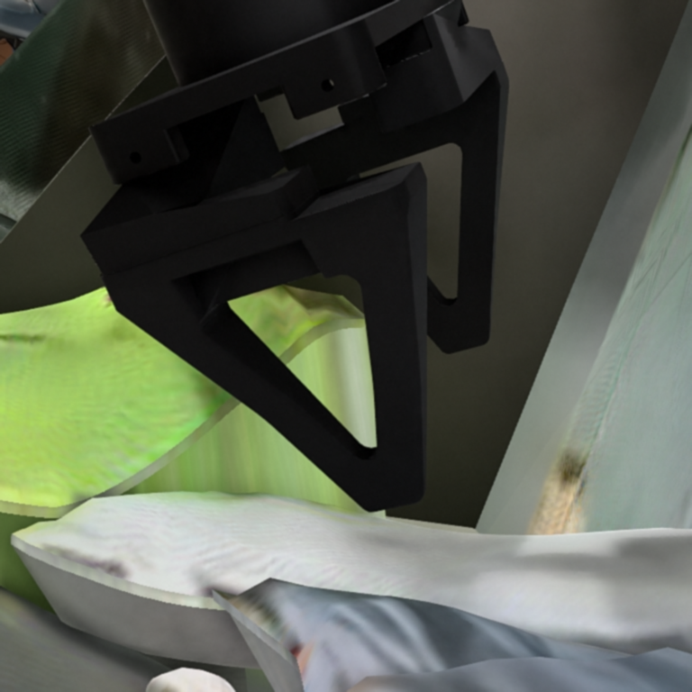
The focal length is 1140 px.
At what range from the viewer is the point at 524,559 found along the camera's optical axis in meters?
0.297

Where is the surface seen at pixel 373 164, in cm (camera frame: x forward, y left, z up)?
(32.7, -0.8, 5.2)

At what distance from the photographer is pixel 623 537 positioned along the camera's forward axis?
311mm

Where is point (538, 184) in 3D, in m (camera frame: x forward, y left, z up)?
(0.429, -0.072, 0.061)

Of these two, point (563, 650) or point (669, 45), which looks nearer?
point (563, 650)

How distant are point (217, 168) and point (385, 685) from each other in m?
0.116

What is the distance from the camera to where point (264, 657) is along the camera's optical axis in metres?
0.269

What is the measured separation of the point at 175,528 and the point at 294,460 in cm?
4.5

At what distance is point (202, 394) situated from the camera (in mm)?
329

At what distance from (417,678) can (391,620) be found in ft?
0.137

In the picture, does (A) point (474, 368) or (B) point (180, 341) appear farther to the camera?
(A) point (474, 368)

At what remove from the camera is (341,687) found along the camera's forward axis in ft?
0.747

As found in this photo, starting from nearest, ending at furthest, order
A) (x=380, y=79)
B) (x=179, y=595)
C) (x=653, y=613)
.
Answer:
(x=380, y=79), (x=653, y=613), (x=179, y=595)

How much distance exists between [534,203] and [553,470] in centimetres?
10.0

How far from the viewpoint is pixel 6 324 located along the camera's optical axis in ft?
1.131

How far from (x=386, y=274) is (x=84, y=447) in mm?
130

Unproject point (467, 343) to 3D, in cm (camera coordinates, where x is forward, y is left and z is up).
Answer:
(33.8, -3.6, 0.1)

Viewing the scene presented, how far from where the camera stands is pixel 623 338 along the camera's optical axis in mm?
400

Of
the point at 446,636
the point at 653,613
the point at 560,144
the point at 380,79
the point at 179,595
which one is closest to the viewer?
the point at 380,79

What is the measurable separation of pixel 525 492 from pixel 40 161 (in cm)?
60.9

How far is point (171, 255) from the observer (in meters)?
0.224

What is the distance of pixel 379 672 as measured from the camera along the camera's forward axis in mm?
229
